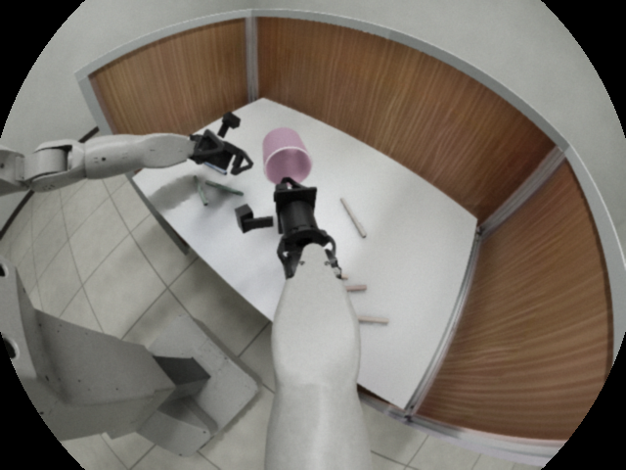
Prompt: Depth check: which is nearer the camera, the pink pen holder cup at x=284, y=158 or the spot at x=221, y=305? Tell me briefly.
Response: Going with the pink pen holder cup at x=284, y=158.

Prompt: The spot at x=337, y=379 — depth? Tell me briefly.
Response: About 0.177 metres from the camera.

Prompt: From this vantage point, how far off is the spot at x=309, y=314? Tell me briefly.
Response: That's 0.221 metres.

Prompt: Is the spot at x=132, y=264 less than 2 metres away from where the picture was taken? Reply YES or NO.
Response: YES.

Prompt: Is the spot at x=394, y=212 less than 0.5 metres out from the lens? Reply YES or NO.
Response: NO.

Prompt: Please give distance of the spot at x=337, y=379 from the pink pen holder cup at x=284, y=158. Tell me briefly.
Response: It's about 0.441 metres.

